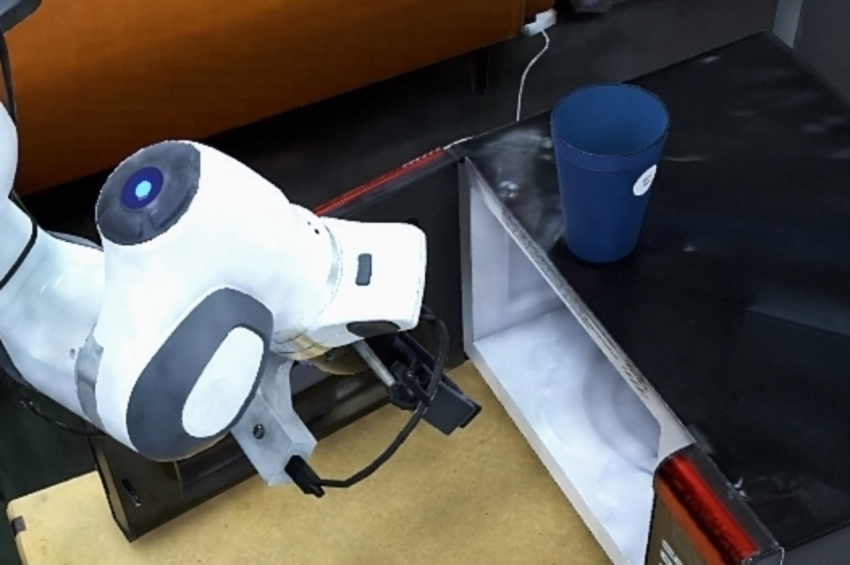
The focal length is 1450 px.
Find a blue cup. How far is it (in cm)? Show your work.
Location: (618, 175)
Edge pixels: (610, 82), (610, 263)
Apparent span = 263 - 82 = 181 px
Actual span ~ 13.9 cm
Depth = focal length * actual span / apparent span = 1450 * 13.9 / 181 = 111.4 cm
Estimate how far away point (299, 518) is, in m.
1.376
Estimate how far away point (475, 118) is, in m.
2.843
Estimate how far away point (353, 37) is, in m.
2.540
